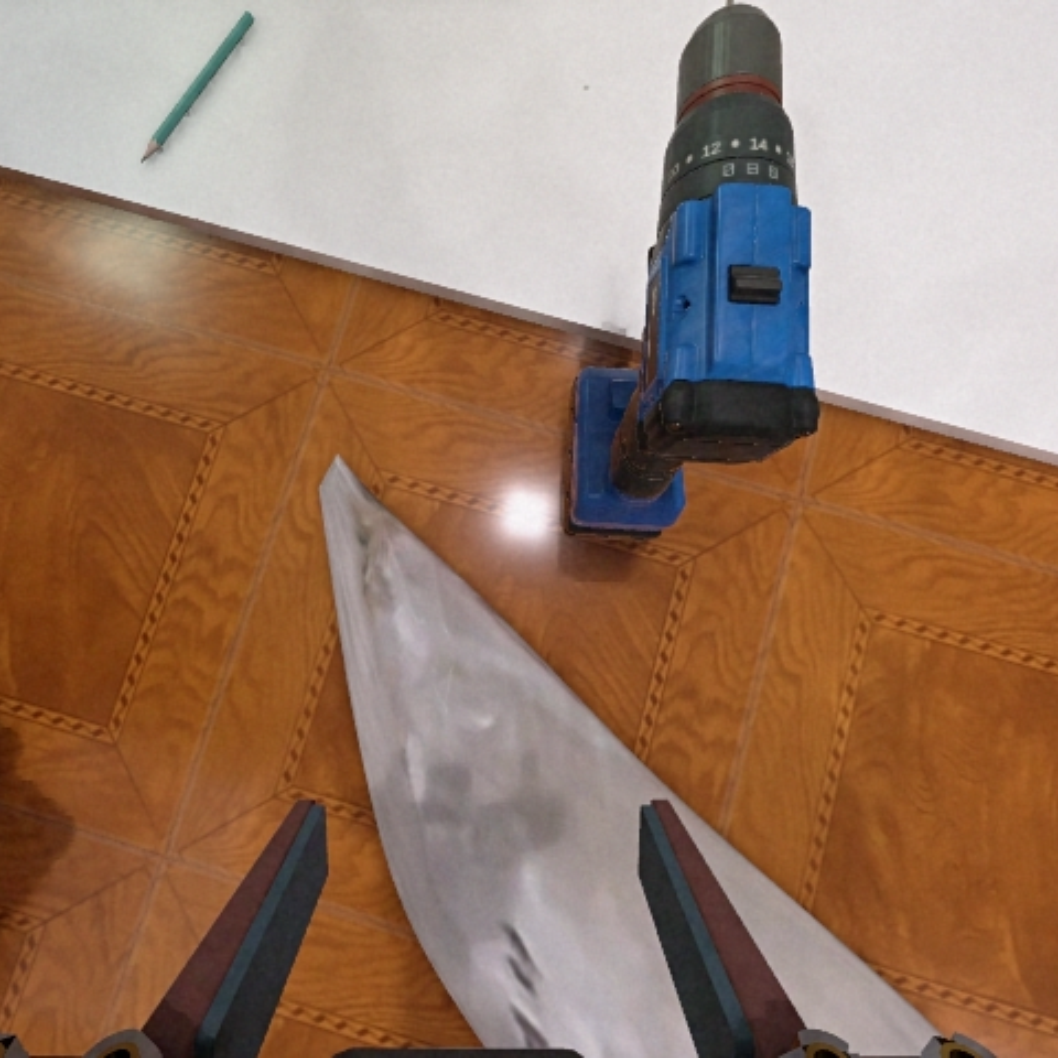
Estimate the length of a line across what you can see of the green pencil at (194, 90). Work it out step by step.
Real size ≈ 15.9 cm
Endpoints: (141, 162), (251, 15)
Size in pixels = √((251 − 141)² + (162 − 15)²) = 184 px
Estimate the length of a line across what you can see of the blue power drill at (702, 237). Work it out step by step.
Real size ≈ 17.9 cm
Endpoints: (691, 462), (715, 11)
Size in pixels = √((715 − 691)² + (462 − 11)²) = 452 px
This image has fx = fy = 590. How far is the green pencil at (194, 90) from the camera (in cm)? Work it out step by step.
Distance from the camera = focal length × real size / size in pixels = 590 × 15.9 / 184 = 51.0 cm
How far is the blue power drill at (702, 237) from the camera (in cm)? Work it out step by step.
Distance from the camera = focal length × real size / size in pixels = 590 × 17.9 / 452 = 23.4 cm
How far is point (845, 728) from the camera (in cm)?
46.0
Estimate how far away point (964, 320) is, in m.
0.48
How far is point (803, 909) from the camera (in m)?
0.44
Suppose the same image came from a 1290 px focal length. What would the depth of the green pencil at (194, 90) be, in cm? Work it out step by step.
Distance from the camera = focal length × real size / size in pixels = 1290 × 15.9 / 184 = 111.5 cm
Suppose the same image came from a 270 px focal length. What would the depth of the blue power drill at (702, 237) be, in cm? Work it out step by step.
Distance from the camera = focal length × real size / size in pixels = 270 × 17.9 / 452 = 10.7 cm
